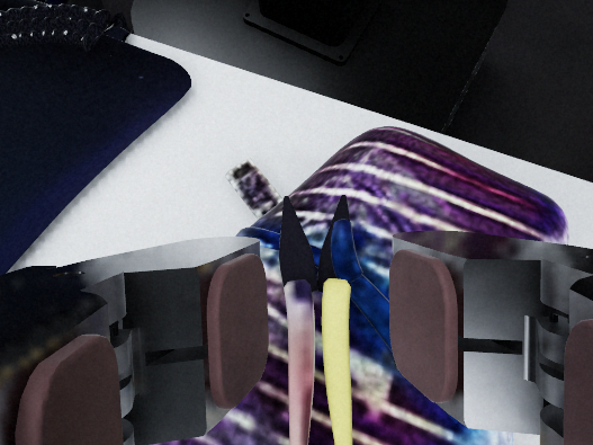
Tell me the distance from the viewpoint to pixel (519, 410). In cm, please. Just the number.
11.2
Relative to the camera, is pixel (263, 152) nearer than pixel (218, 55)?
yes
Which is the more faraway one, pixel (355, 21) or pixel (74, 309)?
pixel (355, 21)
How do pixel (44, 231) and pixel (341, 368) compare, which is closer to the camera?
pixel (341, 368)
